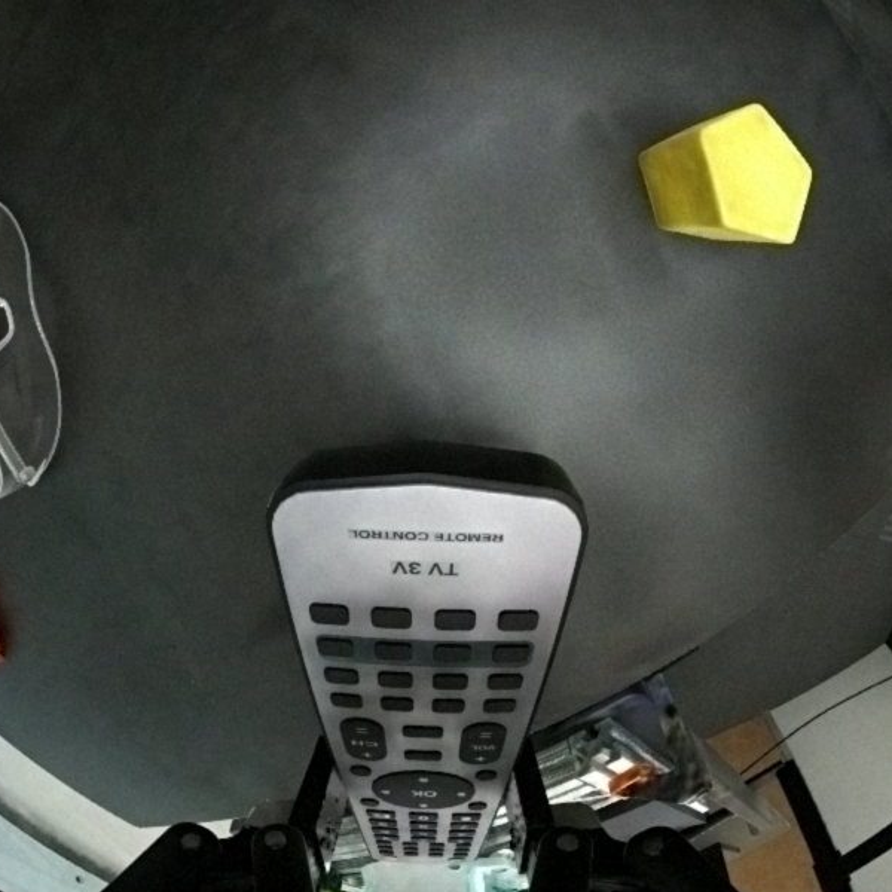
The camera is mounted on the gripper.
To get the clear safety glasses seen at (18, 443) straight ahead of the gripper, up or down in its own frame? Up
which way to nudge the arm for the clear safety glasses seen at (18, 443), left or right Left
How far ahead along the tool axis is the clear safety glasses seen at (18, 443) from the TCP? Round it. About 2 cm
